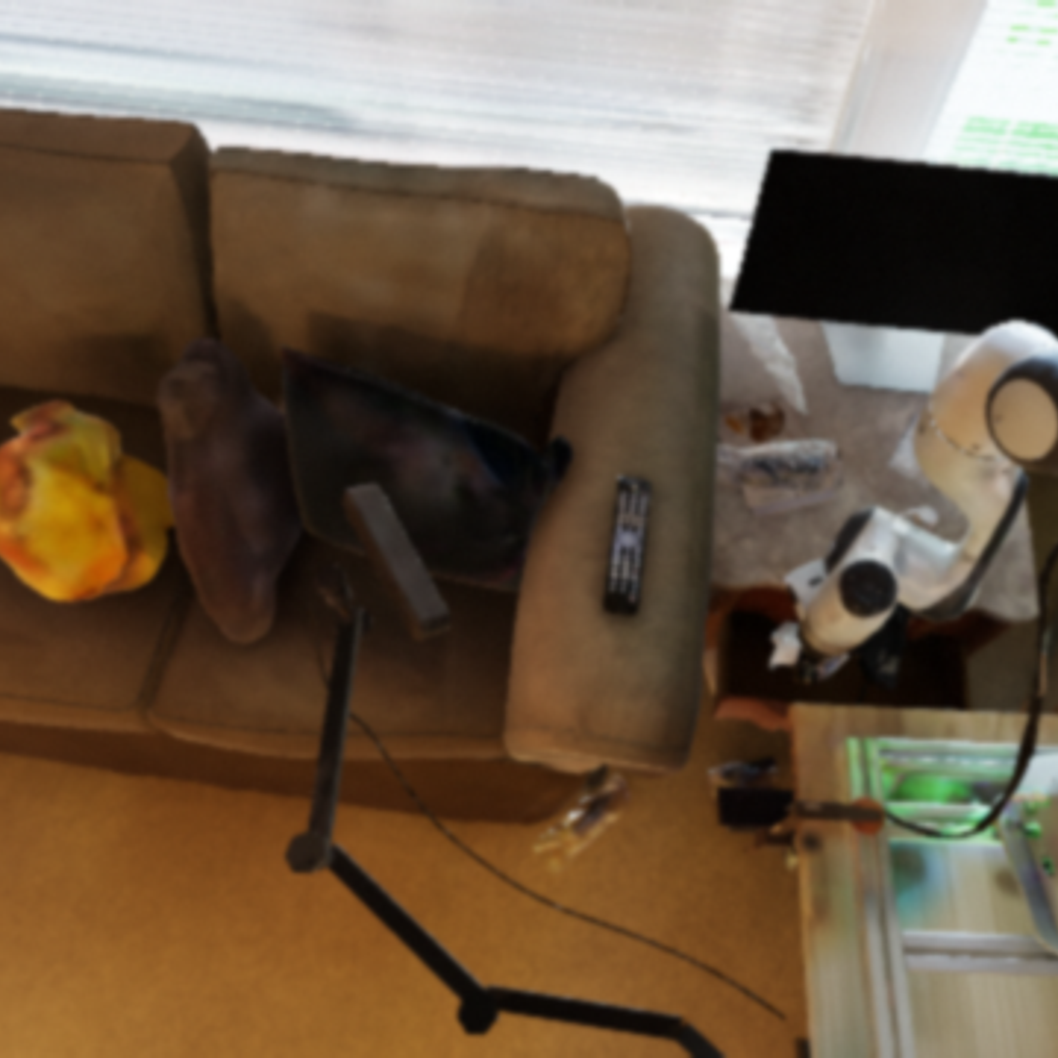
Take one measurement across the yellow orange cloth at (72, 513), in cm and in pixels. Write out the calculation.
True size ≈ 26.1 cm
Opposite edges: (30, 584), (120, 435)
Size in the image = sqrt((120 - 30)^2 + (584 - 435)^2) = 174 px
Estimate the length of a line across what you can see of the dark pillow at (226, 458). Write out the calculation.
True size ≈ 47.9 cm
Opposite edges: (204, 338), (260, 637)
Size in the image = sqrt((260 - 204)^2 + (637 - 338)^2) = 304 px
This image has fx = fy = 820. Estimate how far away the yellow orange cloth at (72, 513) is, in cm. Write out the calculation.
Distance from the camera = focal length * true size / size in the image = 820 * 26.1 / 174 = 123.0 cm
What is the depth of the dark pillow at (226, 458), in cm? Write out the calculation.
Distance from the camera = focal length * true size / size in the image = 820 * 47.9 / 304 = 129.2 cm
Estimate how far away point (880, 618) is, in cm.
98.0
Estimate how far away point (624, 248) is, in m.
1.25
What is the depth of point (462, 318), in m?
1.30
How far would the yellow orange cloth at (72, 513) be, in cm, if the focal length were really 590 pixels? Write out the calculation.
Distance from the camera = focal length * true size / size in the image = 590 * 26.1 / 174 = 88.5 cm
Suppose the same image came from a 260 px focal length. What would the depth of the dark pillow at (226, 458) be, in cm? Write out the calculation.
Distance from the camera = focal length * true size / size in the image = 260 * 47.9 / 304 = 41.0 cm
